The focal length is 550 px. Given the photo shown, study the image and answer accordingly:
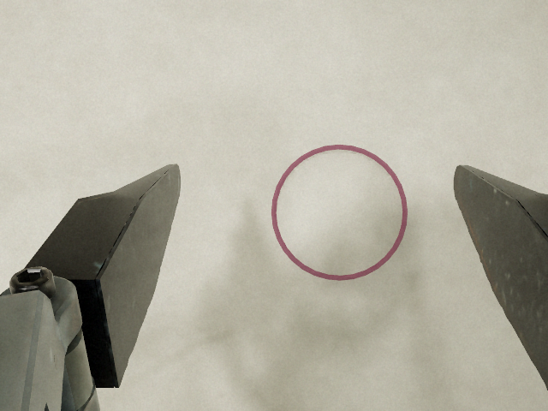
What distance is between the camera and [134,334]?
95 millimetres

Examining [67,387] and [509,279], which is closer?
[67,387]

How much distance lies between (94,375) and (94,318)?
0.011 m

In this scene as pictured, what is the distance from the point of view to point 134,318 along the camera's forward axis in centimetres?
9.5

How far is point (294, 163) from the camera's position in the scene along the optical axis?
7.66 inches

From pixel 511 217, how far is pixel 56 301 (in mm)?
77

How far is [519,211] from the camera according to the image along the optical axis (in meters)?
0.096

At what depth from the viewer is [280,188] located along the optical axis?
0.195m

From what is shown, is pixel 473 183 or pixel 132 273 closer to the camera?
pixel 132 273

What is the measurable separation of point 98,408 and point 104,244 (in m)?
0.024

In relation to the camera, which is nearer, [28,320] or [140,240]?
[28,320]

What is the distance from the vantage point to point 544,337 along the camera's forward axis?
8.7 cm

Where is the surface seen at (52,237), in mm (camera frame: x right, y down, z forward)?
(-35, 5, 88)

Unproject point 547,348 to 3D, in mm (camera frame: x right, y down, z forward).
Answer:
(42, 22, 86)

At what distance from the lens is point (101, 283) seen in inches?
3.06

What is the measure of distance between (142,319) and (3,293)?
0.032m

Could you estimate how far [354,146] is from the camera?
19.5 centimetres

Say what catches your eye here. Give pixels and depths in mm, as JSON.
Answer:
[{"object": "maroon bangle", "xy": [369, 154], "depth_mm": 194}]
